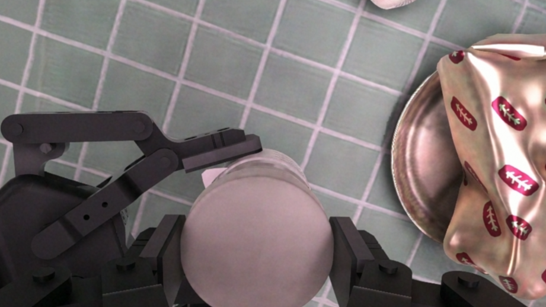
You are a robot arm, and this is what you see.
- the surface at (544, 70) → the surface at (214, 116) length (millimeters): 189
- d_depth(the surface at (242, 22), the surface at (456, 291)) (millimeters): 163
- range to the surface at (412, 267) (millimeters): 302
